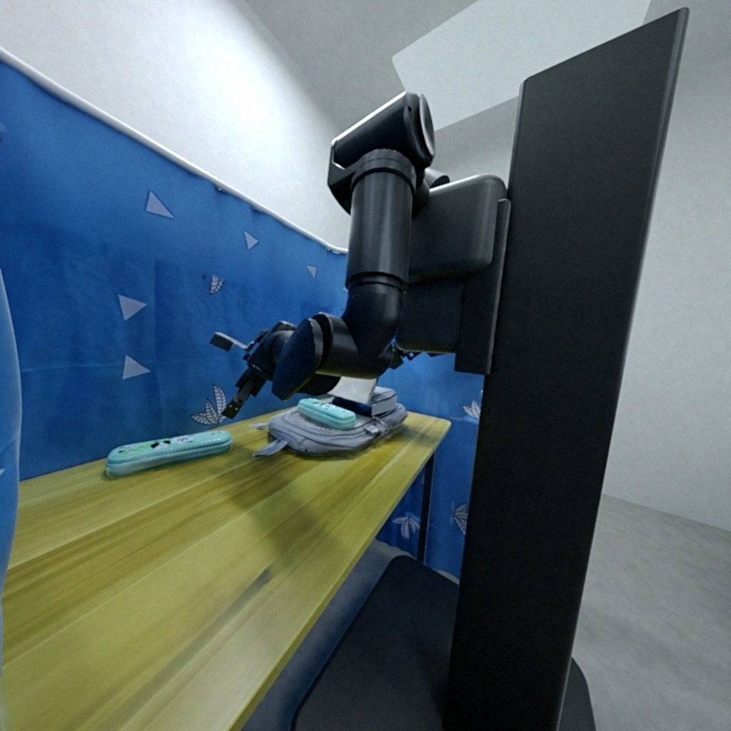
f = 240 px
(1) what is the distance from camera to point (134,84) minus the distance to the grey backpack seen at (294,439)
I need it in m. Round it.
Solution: 0.39m.
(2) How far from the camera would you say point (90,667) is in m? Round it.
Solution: 0.21m.
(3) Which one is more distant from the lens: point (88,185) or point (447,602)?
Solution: Point (447,602).
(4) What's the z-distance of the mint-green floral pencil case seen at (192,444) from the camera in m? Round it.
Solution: 0.55m.
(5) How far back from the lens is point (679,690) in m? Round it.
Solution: 0.77m.
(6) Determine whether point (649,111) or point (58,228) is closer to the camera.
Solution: Point (649,111).
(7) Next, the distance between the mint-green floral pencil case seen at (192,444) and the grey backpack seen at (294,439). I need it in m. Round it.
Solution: 0.22m.
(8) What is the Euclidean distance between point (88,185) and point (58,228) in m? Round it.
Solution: 0.11m.
